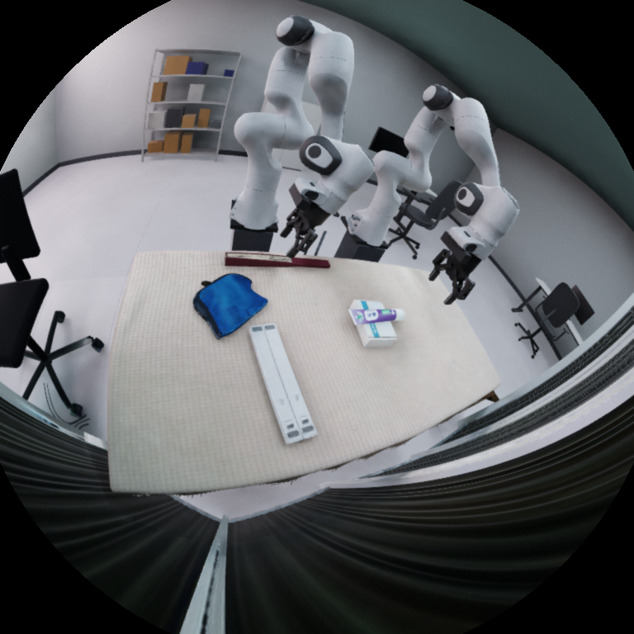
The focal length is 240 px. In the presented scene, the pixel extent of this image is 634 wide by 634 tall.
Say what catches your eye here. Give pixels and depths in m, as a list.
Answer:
- white folded laptop stand [300, 423]: 0.418 m
- white box [385, 332]: 0.621 m
- dark red block [243, 260]: 0.634 m
- purple toothpaste tube [367, 314]: 0.618 m
- blue cloth pouch [222, 308]: 0.517 m
- chair [57, 314]: 0.820 m

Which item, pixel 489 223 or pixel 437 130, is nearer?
pixel 489 223

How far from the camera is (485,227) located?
1.405 ft

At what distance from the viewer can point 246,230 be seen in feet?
2.523

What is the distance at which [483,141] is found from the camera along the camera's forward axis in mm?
414

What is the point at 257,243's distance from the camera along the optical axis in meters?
0.818

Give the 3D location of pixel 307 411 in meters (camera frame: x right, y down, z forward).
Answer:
(-0.018, 0.182, 0.438)

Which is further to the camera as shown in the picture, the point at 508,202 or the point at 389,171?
the point at 389,171

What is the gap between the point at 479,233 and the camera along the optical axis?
443 millimetres

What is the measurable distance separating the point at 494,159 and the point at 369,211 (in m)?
0.540

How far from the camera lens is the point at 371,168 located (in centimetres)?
47.5

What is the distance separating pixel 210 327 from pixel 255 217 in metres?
0.435

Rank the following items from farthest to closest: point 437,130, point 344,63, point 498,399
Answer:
1. point 498,399
2. point 437,130
3. point 344,63

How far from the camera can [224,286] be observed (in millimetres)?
553

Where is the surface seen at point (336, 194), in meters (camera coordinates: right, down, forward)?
(0.045, -0.287, 0.513)

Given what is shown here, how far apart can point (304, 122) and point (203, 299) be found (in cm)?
58.2

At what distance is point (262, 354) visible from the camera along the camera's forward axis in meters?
0.484

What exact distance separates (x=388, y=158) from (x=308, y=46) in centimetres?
47.8
